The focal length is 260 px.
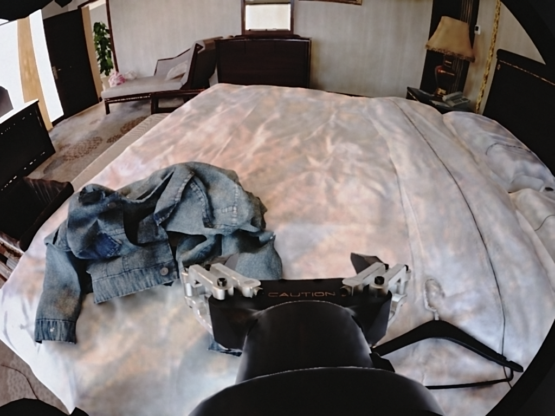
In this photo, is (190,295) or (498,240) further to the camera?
(498,240)

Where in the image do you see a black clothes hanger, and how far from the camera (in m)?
(462, 337), 0.343 m

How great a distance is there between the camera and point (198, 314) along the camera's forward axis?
14.2 cm

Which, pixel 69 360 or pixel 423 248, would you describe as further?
pixel 423 248

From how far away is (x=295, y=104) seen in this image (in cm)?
127.0

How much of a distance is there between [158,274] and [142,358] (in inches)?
6.86

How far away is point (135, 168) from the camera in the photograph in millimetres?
788

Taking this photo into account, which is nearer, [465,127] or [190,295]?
[190,295]

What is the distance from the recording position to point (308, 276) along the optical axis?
0.489 metres

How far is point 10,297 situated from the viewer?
1.188ft

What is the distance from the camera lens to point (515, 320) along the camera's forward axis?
31.6 centimetres

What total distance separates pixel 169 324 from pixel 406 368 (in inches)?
16.54

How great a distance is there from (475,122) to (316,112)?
1013mm

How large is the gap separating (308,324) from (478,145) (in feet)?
4.520

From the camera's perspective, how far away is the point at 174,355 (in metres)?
0.336

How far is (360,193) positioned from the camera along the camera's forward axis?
0.683 meters

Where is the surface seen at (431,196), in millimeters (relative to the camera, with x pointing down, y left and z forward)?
(-30, -417, 603)

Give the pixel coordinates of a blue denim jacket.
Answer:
(133, 232)

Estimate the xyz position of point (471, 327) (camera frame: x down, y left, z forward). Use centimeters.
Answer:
(22.9, -37.3, 35.2)
